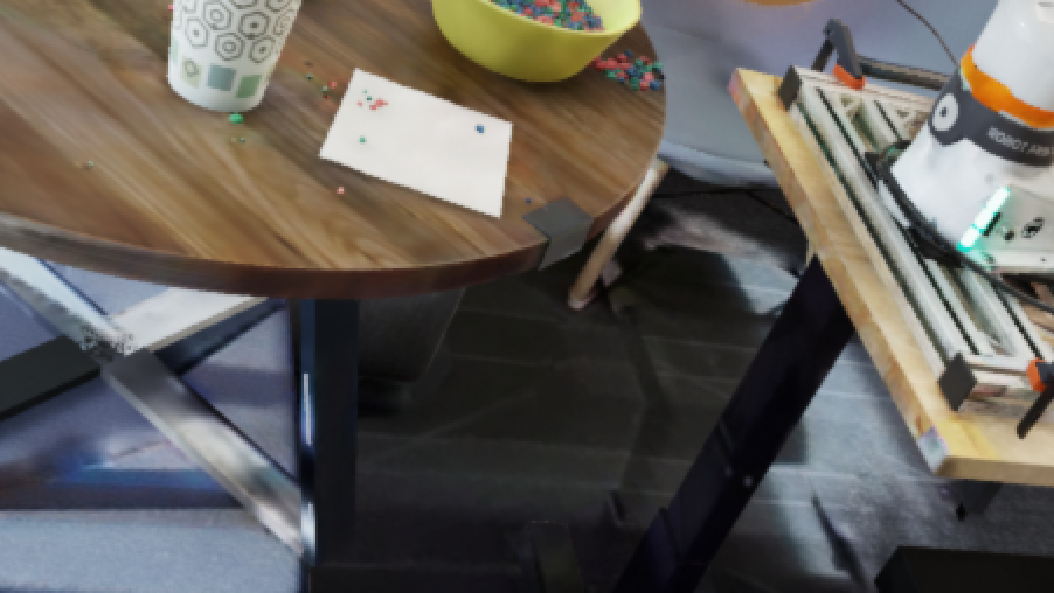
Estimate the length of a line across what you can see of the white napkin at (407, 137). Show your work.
Physical size: about 11.9 cm
Edge pixels: (336, 112), (504, 171)
Size in the image = sqrt((504 - 336)^2 + (171 - 112)^2) = 178 px
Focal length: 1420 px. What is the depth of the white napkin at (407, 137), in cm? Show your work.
Depth = focal length * physical size / size in the image = 1420 * 11.9 / 178 = 94.9 cm
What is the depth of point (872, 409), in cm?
284.6
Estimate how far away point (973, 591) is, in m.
2.166
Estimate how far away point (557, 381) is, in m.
2.530
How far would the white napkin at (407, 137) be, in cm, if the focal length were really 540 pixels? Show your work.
Depth = focal length * physical size / size in the image = 540 * 11.9 / 178 = 36.1 cm
